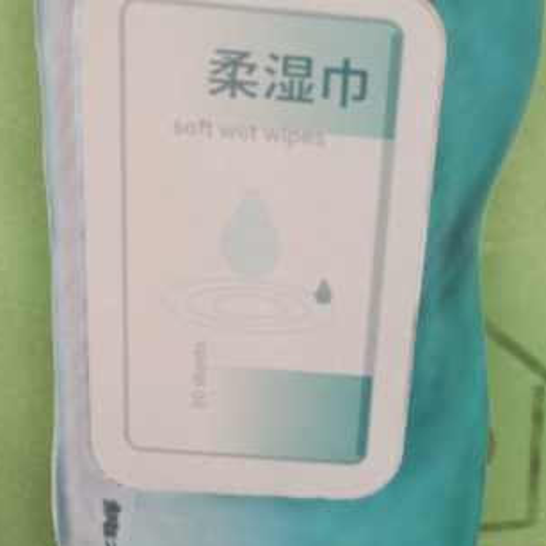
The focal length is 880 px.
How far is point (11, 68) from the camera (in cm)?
19.8
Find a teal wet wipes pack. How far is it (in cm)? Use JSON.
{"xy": [333, 486], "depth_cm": 18.7}
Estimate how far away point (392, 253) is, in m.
0.170
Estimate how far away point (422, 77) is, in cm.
15.9
